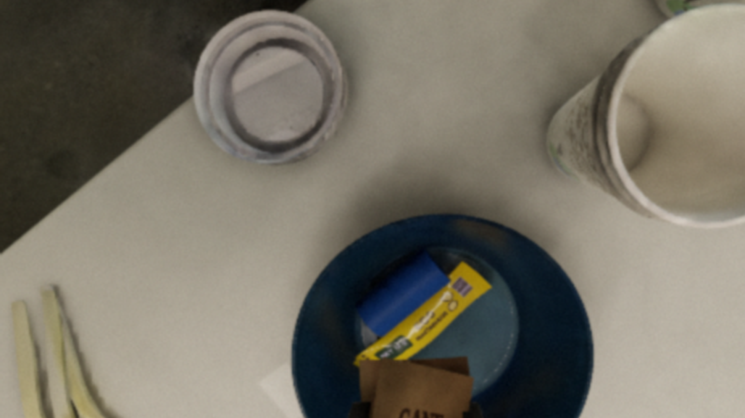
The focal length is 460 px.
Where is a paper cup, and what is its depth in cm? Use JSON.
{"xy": [703, 128], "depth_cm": 24.7}
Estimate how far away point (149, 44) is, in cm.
112.6
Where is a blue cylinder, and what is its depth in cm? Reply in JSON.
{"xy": [412, 292], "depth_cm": 29.5}
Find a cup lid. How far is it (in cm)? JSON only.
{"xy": [247, 107], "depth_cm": 29.5}
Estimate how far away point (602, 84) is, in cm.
20.1
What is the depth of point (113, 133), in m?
1.15
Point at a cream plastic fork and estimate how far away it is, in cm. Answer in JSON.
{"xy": [58, 401], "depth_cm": 32.1}
